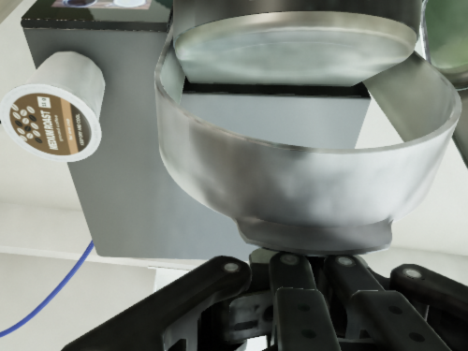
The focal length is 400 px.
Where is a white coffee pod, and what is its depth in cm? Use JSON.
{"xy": [71, 92], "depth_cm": 19.3}
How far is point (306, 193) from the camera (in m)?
0.121
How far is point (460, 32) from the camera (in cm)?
39.8
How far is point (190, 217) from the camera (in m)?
0.324
